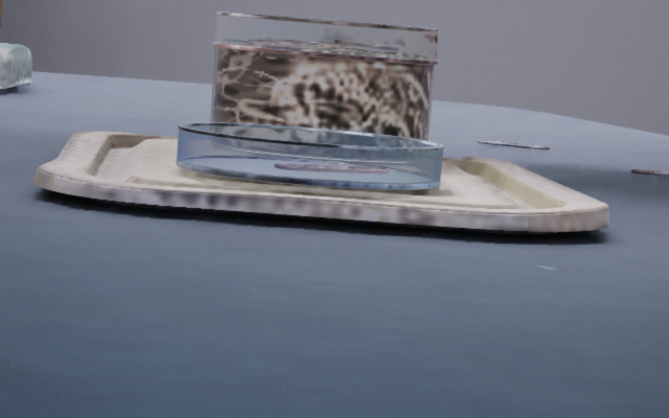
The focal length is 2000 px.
Query: What's the additional depth of the point at (77, 201) compared with the point at (192, 399)? Use a full sentence.
Result: Relative to the camera, the point at (77, 201) is deeper than the point at (192, 399) by 20.6 cm.
Query: Depth-wise, how much farther is the point at (236, 204) than the point at (477, 405)? Use a full sentence.
Result: With the point at (477, 405) set to zero depth, the point at (236, 204) sits at 17.6 cm.
Query: Where along the depth axis is the point at (598, 388), counting from the camera? Use a full sentence.
Result: The point at (598, 388) is at a depth of 24.8 cm.
